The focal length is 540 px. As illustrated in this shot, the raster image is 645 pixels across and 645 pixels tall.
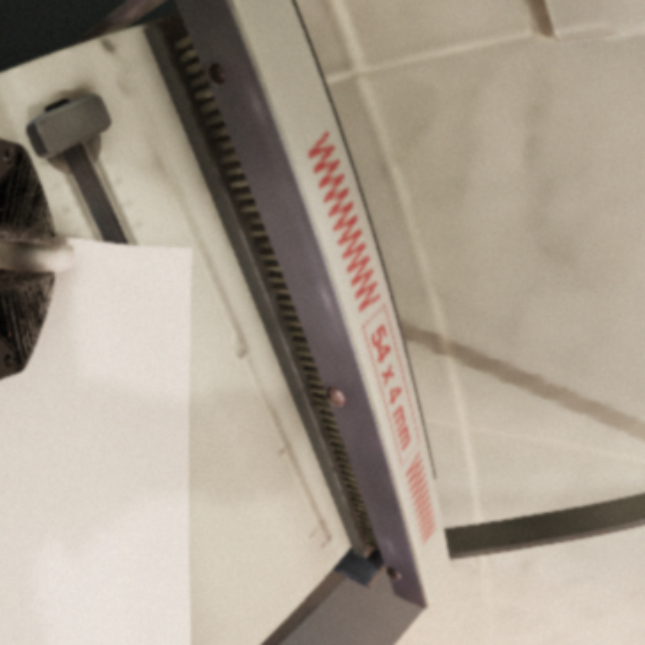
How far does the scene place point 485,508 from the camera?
56.5 cm

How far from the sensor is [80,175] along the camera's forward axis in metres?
0.190

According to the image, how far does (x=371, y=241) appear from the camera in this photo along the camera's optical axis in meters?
0.214

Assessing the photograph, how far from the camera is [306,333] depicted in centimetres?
22.6

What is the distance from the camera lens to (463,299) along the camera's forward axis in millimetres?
425

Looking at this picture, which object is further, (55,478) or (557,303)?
(557,303)

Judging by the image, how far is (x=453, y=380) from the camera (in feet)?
1.593

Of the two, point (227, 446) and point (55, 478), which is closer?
point (55, 478)

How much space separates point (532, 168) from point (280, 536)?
276mm

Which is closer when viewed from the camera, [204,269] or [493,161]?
[204,269]

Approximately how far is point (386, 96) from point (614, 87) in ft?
0.526

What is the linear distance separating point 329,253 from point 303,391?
10.4cm

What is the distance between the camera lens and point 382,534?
28.6 centimetres

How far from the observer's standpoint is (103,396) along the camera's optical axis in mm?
208

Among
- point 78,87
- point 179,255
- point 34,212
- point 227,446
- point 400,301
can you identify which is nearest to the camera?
point 34,212

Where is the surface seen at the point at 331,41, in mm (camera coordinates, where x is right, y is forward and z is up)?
(12, 353, 201)

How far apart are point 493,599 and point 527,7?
70.8 centimetres

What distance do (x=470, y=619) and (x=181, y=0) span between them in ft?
2.874

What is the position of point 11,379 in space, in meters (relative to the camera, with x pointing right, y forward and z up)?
(-0.115, 0.177, -0.023)

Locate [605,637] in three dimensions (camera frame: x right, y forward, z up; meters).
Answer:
(0.380, 0.557, -0.405)

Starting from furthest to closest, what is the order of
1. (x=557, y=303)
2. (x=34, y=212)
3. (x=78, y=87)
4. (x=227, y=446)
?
(x=557, y=303) > (x=227, y=446) > (x=78, y=87) > (x=34, y=212)

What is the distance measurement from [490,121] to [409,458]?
0.705 ft

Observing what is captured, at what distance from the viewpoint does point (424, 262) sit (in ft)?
1.403
